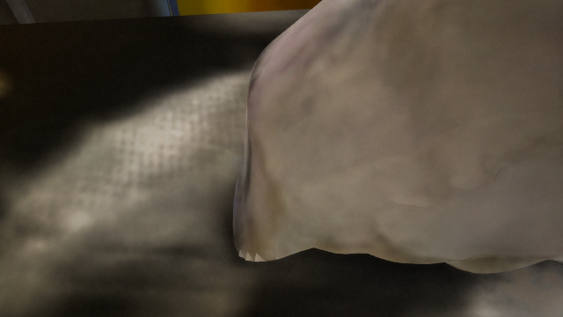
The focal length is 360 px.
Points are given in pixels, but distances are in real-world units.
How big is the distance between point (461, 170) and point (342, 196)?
17 mm

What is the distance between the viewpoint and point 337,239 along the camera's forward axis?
6.3 centimetres

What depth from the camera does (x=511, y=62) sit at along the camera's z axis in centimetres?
4.5

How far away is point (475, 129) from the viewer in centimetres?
4.7

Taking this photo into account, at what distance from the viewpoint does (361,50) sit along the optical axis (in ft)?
0.189

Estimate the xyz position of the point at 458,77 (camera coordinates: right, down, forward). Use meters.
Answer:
(0.023, -0.011, 0.047)

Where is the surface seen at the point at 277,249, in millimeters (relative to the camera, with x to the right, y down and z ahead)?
(-1, 17, 67)

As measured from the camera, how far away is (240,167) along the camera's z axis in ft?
0.311

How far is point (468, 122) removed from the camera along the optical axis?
4.7cm

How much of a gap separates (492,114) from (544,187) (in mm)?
12

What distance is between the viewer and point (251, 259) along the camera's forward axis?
7.4cm

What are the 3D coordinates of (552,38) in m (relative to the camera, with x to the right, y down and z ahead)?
(0.033, -0.015, 0.045)

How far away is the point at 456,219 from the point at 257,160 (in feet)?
0.112

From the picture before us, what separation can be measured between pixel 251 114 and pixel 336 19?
0.92 inches

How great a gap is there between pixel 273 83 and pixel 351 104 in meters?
0.019

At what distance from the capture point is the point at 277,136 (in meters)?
0.062

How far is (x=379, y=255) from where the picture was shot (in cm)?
6.6

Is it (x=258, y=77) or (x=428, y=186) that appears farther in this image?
(x=258, y=77)
